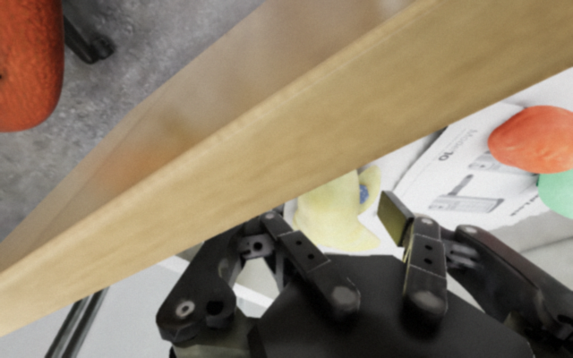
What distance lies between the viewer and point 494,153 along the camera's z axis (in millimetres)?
181

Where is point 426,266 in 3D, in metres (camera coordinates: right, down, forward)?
(0.052, 0.032, 0.079)

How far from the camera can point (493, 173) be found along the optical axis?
223 mm

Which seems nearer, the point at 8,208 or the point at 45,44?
the point at 45,44

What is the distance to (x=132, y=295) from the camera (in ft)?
1.139

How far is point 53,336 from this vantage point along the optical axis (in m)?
0.402

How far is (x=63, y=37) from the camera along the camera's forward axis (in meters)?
0.355

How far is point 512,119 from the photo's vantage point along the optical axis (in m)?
0.167

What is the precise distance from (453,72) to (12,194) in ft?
5.731

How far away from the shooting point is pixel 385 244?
1.021 ft

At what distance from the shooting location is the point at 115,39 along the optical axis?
0.693 metres

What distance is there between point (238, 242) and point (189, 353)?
0.043 meters

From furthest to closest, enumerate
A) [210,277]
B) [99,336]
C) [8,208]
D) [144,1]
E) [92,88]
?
[8,208] → [92,88] → [144,1] → [99,336] → [210,277]

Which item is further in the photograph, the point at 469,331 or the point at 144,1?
the point at 144,1

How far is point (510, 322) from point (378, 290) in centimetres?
4.5

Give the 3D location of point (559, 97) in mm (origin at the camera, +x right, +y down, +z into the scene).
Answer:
(222, -67, 173)

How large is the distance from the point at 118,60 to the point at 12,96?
494mm
